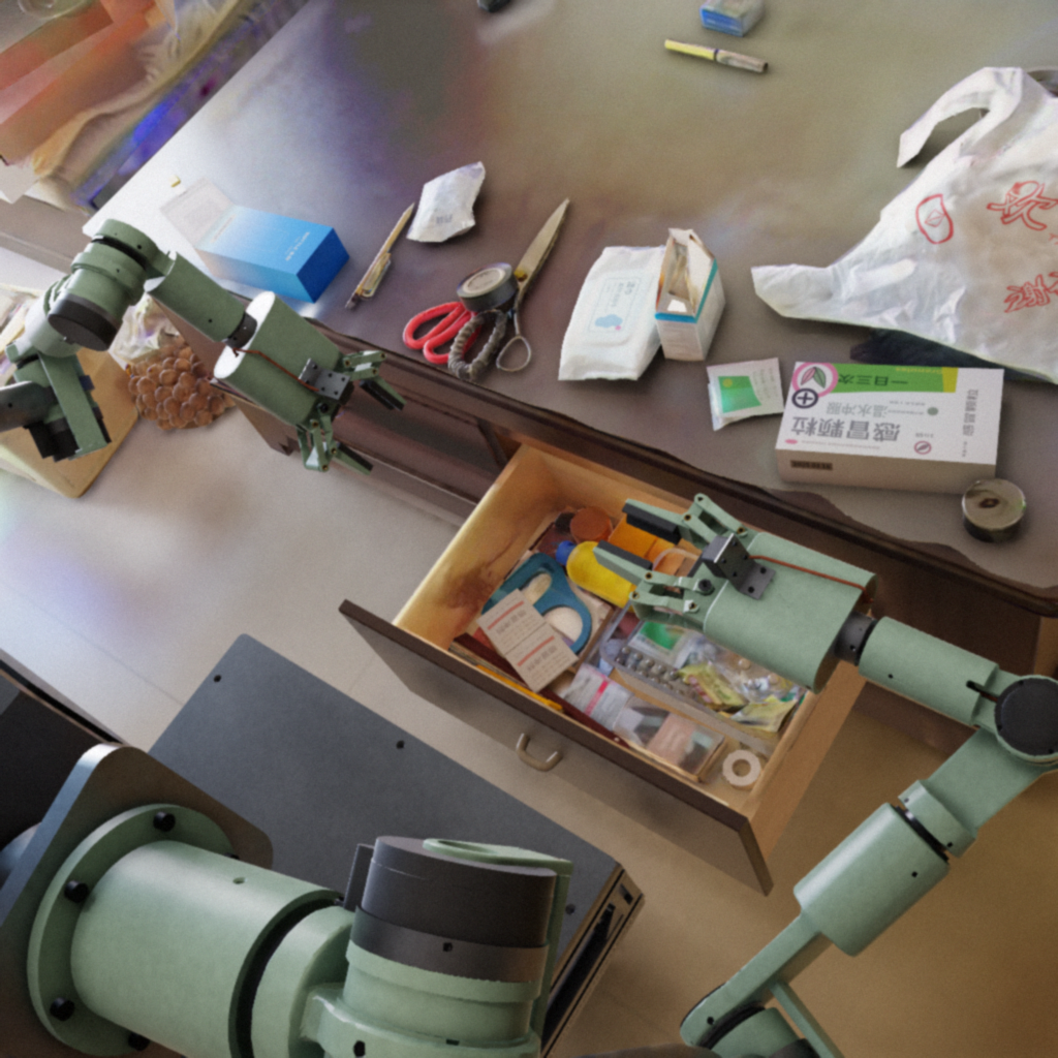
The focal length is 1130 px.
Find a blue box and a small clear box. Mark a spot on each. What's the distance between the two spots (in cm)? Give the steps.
Blue box: pixel (229, 249), depth ~ 136.5 cm
Small clear box: pixel (680, 734), depth ~ 122.5 cm
Offset in the image plane ~ 76.9 cm
Depth offset = 136.5 - 122.5 = 14.0 cm
Straight-line distance = sqrt(offset in the image plane**2 + depth offset**2) = sqrt(76.9**2 + 14.0**2) = 78.2 cm
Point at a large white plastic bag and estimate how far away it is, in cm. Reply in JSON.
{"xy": [992, 234], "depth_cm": 101.0}
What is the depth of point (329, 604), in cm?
175.4
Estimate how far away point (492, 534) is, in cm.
137.7
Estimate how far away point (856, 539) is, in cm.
100.6
